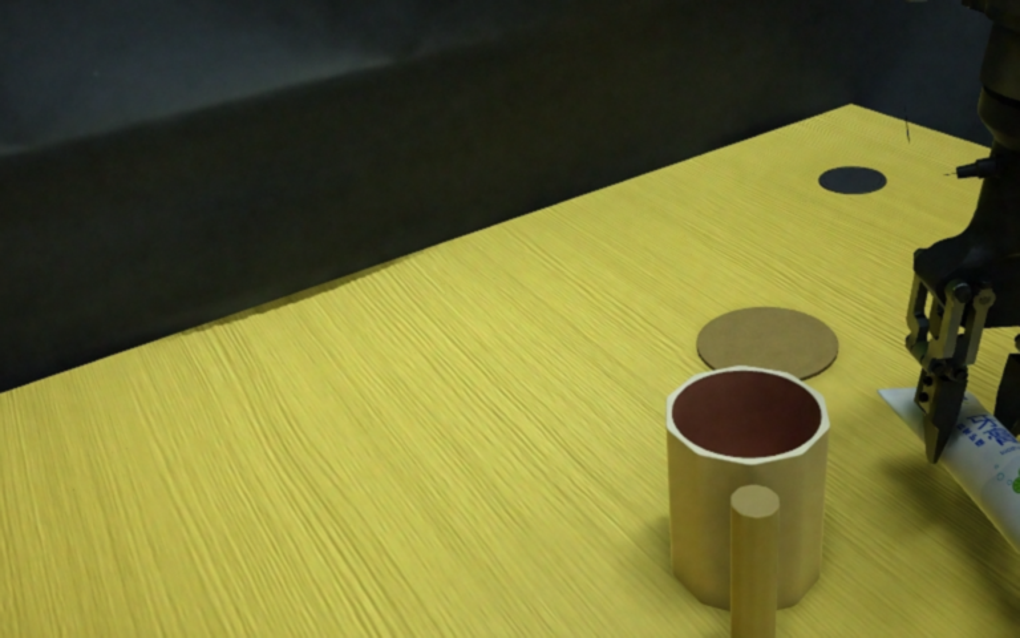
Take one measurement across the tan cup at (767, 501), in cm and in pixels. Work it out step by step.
Real size ~ 7.8 cm
Opposite edges: (669, 501), (824, 501)
Size in pixels = 824 - 669 = 155 px
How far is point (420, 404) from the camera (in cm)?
72.8
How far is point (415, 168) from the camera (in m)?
0.857
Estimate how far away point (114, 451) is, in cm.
72.1
